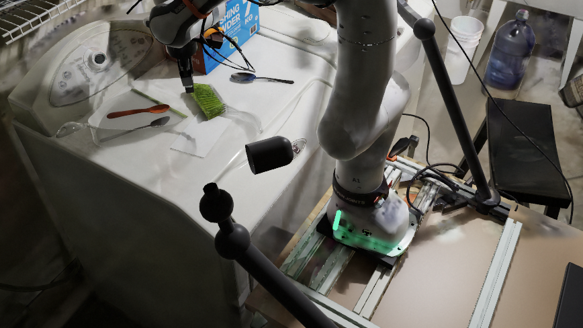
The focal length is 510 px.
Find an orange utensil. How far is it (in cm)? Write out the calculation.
Position in the image: (162, 109)
Endpoints: (107, 117), (169, 107)
Apparent size = sqrt((169 - 107)**2 + (117 - 107)**2) = 63 px
Physical size ~ 16.2 cm
Distance from the camera = focal length * physical size / apparent size = 510 * 16.2 / 63 = 131.1 cm
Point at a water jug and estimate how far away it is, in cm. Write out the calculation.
Position in the image: (502, 58)
Endpoints: (491, 47), (529, 60)
Apparent size = sqrt((529 - 491)**2 + (60 - 47)**2) = 40 px
Physical size ~ 20.8 cm
Distance from the camera = focal length * physical size / apparent size = 510 * 20.8 / 40 = 265.2 cm
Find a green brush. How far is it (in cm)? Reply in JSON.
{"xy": [203, 93], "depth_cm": 139.9}
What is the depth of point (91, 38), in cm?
137.5
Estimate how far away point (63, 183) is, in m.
1.404
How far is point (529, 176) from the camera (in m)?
1.597
